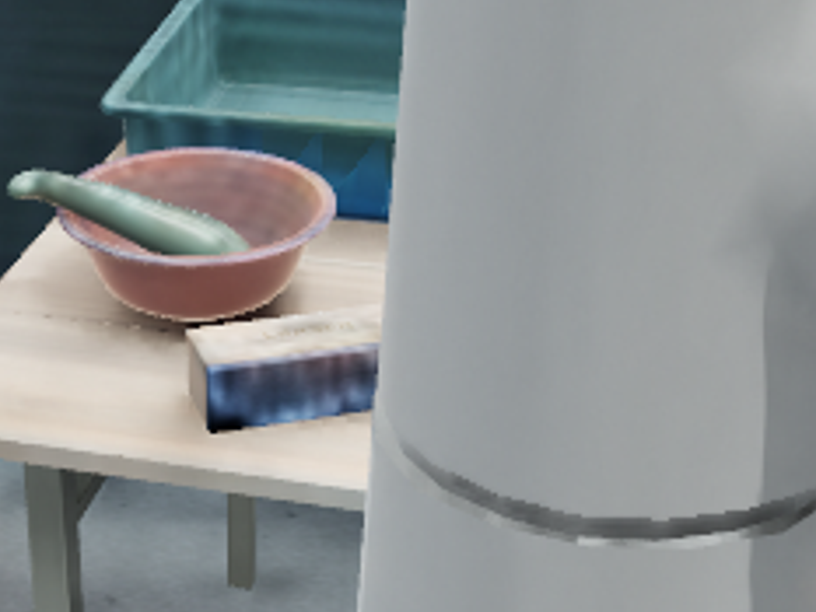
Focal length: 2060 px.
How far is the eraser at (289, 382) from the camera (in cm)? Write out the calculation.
Physical span ≈ 6.0 cm
Edges: (281, 319), (295, 423)
Span in the image = √((295 - 281)² + (423 - 319)²) = 105 px
Depth = focal length · physical span / span in the image = 2060 · 6.0 / 105 = 117.7 cm
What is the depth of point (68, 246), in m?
1.32
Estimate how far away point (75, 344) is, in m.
1.20
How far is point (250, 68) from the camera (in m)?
1.54
